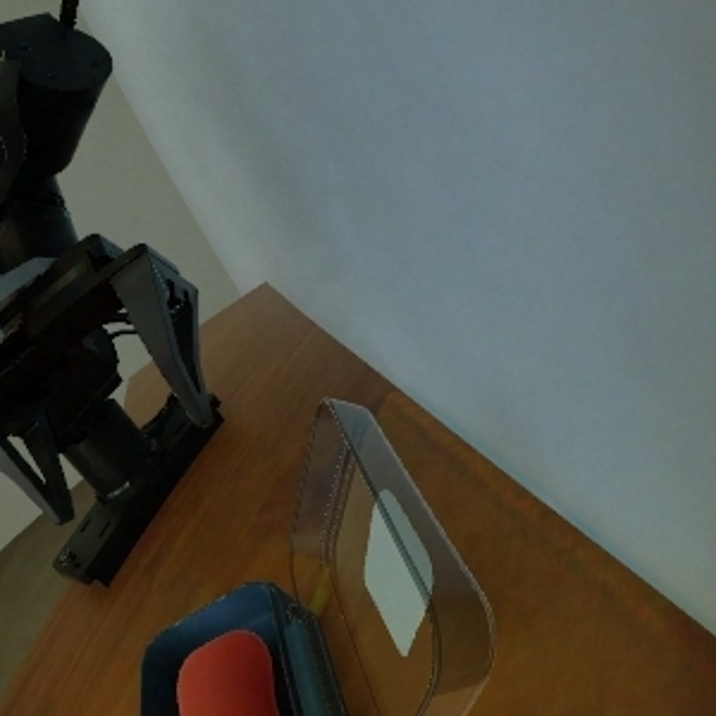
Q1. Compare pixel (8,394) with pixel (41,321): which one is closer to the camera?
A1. Pixel (41,321)

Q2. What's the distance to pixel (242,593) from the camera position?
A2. 208 millimetres

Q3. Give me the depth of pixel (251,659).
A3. 176 millimetres

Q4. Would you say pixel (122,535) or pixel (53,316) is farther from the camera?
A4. Pixel (122,535)

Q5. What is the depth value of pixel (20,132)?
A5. 179 millimetres

